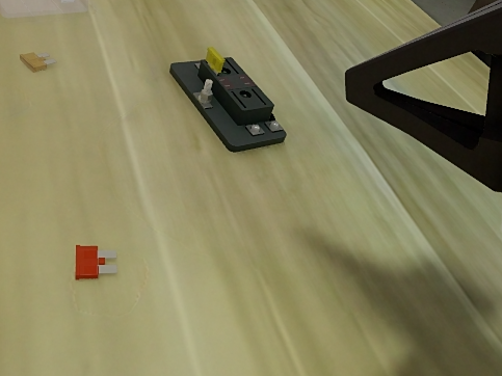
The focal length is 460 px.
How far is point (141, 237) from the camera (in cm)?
24.0
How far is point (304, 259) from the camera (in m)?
0.255
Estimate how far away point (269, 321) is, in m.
0.223
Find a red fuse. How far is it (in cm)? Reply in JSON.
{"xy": [83, 263], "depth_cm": 21.7}
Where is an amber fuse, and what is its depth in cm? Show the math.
Location: (37, 60)
Opposite edges: (24, 63), (53, 58)
Size in pixels = sqrt((53 - 24)**2 + (63 - 58)**2) = 29 px
Actual size ~ 2.0 cm
Depth = focal length * actual size / size in pixels = 460 * 2.0 / 29 = 31.7 cm
